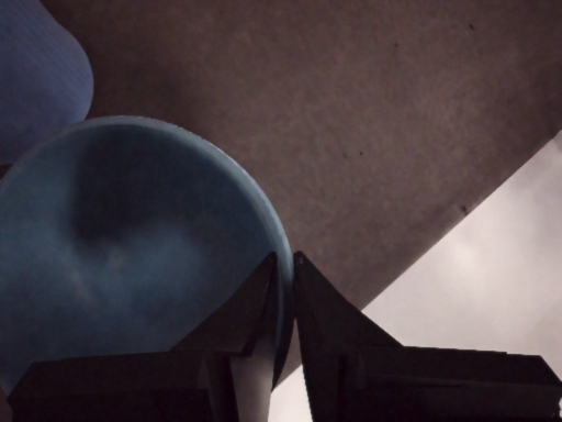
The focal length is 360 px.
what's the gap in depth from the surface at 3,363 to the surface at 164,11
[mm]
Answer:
113 mm
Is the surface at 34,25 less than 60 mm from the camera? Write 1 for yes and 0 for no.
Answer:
0
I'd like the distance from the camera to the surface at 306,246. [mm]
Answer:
261 mm
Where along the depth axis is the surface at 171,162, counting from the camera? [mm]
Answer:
150 mm
